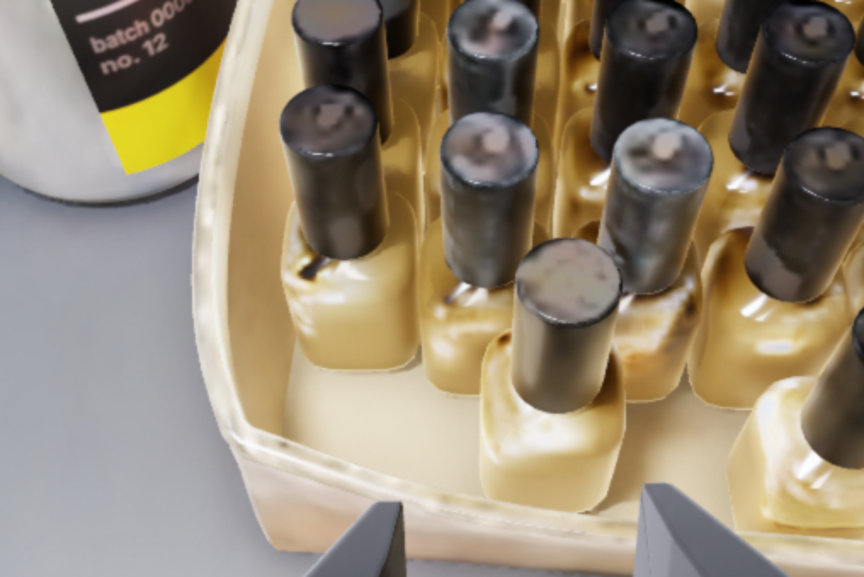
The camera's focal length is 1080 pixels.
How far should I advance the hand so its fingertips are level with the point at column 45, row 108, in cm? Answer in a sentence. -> Depth-wise, along the approach, the point at column 45, row 108 lies in front of the fingers by 12.2 cm.
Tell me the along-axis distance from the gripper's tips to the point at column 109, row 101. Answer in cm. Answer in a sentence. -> The point at column 109, row 101 lies ahead of the gripper tips, along the gripper axis, by 12.4 cm.
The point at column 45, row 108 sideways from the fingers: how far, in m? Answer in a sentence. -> Seen from the wrist camera, the point at column 45, row 108 is offset from the fingertips by 0.090 m to the left.
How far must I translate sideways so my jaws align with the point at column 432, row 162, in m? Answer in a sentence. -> Compared with the fingertips, the point at column 432, row 162 sits off to the side by 0.013 m to the left.
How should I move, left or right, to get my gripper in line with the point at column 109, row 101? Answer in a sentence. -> For alignment with the point at column 109, row 101, the direction of travel is left.
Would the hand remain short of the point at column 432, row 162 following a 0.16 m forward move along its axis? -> No.
